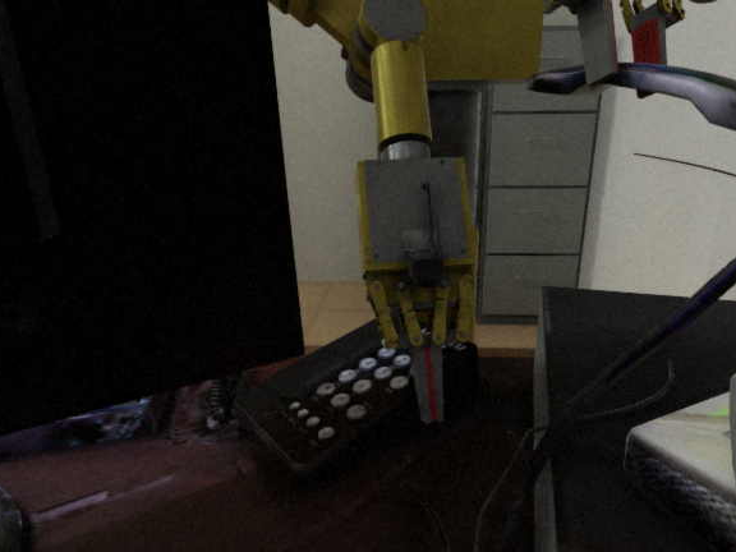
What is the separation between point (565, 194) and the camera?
6.642 ft

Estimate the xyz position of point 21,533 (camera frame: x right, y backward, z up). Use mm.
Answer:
(-219, -314, -163)

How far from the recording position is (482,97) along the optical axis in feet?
6.39

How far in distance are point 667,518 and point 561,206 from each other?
2.04m

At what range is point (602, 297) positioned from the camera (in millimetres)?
408

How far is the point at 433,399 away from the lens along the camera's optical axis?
1.203 ft

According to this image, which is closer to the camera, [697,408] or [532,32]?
[697,408]

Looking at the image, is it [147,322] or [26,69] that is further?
[147,322]

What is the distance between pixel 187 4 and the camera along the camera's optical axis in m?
0.29

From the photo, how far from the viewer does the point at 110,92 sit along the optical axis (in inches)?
11.04

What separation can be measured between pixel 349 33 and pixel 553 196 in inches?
70.26

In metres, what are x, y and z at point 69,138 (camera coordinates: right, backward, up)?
(-0.167, -0.276, 0.077)

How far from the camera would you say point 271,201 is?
1.101ft

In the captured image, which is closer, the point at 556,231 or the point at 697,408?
the point at 697,408

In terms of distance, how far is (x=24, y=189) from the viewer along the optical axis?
252 millimetres

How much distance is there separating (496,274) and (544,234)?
11.19 inches

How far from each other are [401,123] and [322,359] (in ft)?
0.74
